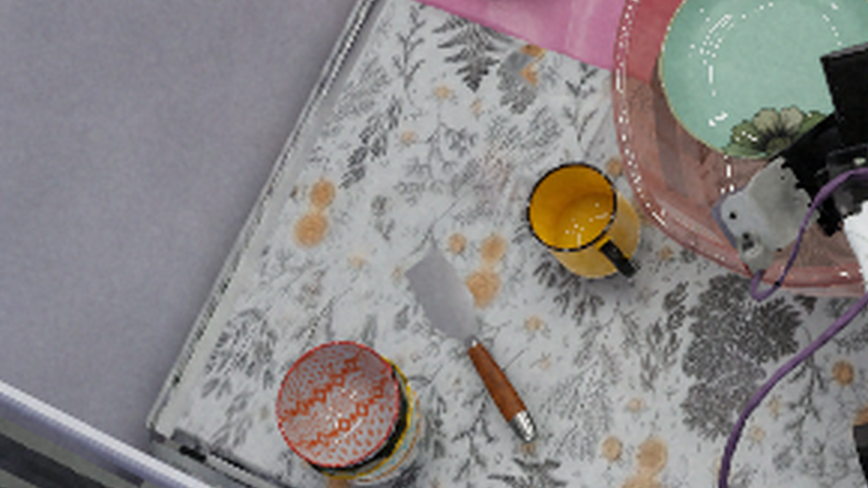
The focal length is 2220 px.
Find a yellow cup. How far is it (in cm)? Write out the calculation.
Pixel: (600, 217)
Opposite edges: (541, 176), (637, 272)
Span in the image = √((637 − 541)² + (272 − 176)²) = 136 px
Real span ≈ 12.9 cm
Distance from the camera = focal length × real span / span in the image = 2220 × 12.9 / 136 = 210.6 cm
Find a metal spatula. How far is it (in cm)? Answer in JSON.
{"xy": [453, 312], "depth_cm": 214.9}
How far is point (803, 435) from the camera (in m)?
1.962
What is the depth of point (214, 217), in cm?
226.4
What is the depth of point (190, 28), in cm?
214.3
